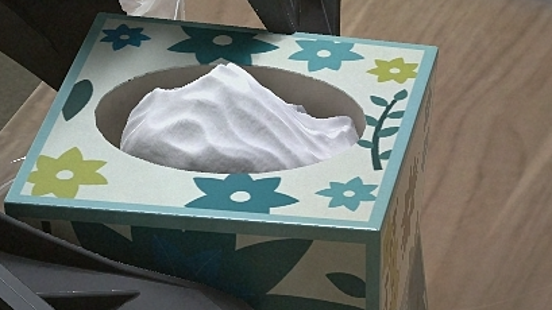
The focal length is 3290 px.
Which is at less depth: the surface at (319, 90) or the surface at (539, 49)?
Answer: surface at (319, 90)
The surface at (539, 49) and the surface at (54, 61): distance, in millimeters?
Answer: 382
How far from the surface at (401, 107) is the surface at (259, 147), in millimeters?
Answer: 50
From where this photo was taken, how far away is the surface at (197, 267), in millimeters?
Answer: 947
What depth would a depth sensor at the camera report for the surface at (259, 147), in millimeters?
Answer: 967
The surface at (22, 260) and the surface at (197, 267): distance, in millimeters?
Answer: 51
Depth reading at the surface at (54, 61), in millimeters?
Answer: 1047
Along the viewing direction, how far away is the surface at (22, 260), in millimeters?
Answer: 934
